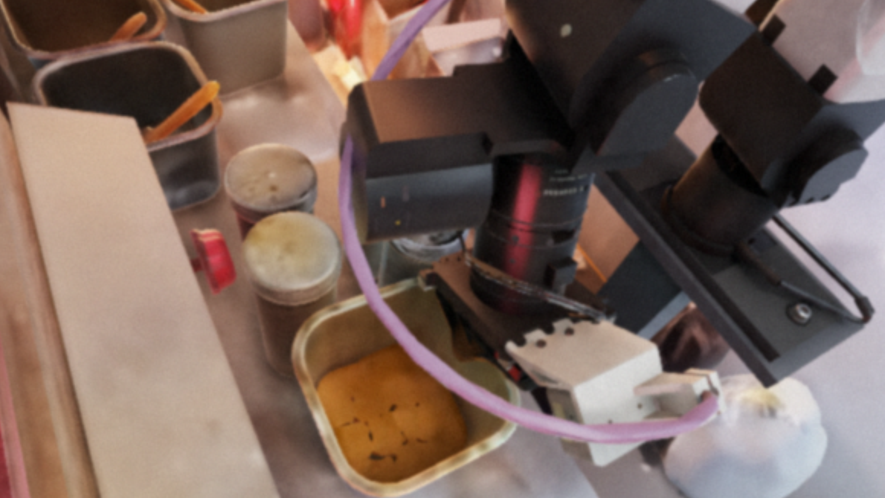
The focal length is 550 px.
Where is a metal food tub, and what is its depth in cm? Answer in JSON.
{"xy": [72, 25], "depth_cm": 58.0}
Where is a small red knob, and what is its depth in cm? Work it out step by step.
Location: (206, 243)
Endpoints: (199, 230), (222, 288)
Size in pixels = sqrt((222 - 199)^2 + (288 - 230)^2) = 62 px
Physical size ≈ 4.4 cm
Distance = focal length * physical size / size in pixels = 550 * 4.4 / 62 = 39.0 cm
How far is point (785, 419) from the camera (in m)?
1.014
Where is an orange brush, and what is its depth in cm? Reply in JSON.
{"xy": [206, 98], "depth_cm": 46.3}
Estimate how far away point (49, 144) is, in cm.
30.8
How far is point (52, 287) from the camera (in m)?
0.255
